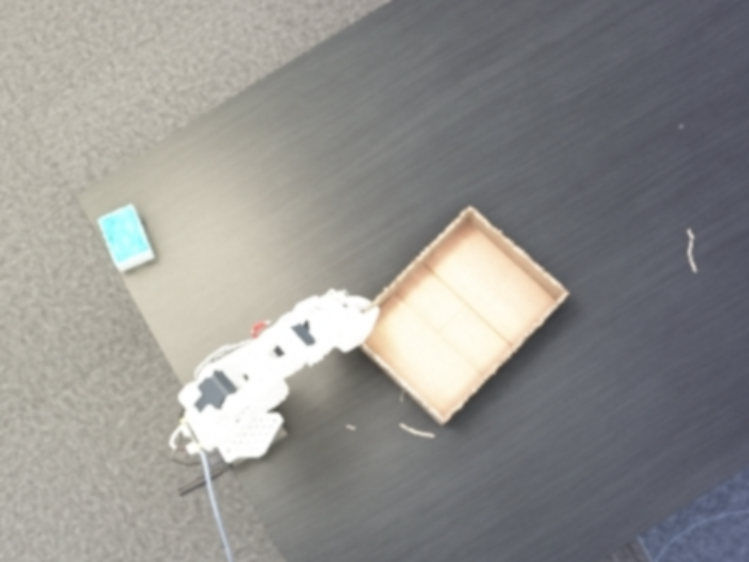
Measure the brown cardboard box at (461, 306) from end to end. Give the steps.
Actual size ≈ 23.4 cm
Opposite edges: (393, 378), (519, 248)
Size in the image = √((519 - 393)² + (378 - 248)²) = 181 px
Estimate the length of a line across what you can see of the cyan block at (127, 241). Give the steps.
Actual size ≈ 7.6 cm
Opposite edges: (115, 212), (136, 264)
Size in the image = √((136 - 115)² + (264 - 212)²) = 56 px
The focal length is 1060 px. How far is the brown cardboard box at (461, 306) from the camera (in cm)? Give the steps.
Distance from the camera = focal length · actual size / size in the image = 1060 · 23.4 / 181 = 137.0 cm
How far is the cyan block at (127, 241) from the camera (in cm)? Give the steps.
Distance from the camera = focal length · actual size / size in the image = 1060 · 7.6 / 56 = 143.9 cm
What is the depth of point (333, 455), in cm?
135.7
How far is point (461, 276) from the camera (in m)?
1.389
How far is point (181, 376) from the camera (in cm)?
140.1
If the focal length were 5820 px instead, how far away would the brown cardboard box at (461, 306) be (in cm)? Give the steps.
Distance from the camera = focal length · actual size / size in the image = 5820 · 23.4 / 181 = 752.4 cm
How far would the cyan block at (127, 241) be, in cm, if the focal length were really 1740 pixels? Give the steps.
Distance from the camera = focal length · actual size / size in the image = 1740 · 7.6 / 56 = 236.1 cm
